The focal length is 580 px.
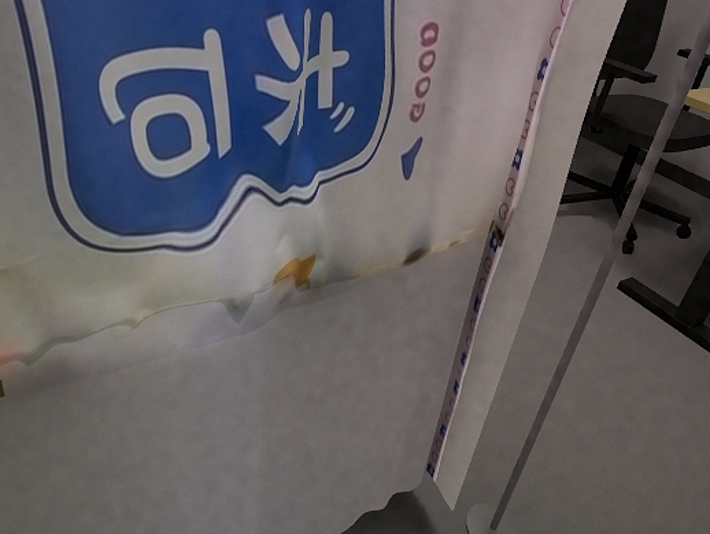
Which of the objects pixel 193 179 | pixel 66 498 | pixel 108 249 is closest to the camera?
pixel 108 249

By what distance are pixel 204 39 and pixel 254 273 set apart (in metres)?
0.251

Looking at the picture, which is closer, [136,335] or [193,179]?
[193,179]

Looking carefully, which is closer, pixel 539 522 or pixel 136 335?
pixel 136 335

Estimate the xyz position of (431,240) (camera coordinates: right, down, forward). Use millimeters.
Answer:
(112, -39, 859)

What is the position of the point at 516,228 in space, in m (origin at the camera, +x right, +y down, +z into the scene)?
(0.251, -0.061, 0.913)

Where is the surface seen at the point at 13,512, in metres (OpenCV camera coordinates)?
(-0.395, 0.283, 0.664)

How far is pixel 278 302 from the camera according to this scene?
2.360 ft

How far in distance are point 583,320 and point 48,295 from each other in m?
0.795

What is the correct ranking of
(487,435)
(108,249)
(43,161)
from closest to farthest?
(43,161), (108,249), (487,435)

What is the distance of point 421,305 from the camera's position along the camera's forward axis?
3.066 ft

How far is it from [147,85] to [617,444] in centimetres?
151.6

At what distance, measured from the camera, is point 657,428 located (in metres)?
1.634

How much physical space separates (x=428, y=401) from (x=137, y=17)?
85.6 cm

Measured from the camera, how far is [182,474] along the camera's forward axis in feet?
2.622

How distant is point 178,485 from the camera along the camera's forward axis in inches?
31.68

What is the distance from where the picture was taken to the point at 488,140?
2.650ft

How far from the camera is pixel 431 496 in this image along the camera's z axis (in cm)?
137.2

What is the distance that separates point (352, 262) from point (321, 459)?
1.283 feet

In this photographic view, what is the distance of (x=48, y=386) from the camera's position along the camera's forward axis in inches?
23.62

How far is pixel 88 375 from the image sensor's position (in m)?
0.619

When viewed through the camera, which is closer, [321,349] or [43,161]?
[43,161]

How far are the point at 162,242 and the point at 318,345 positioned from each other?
32.2 cm
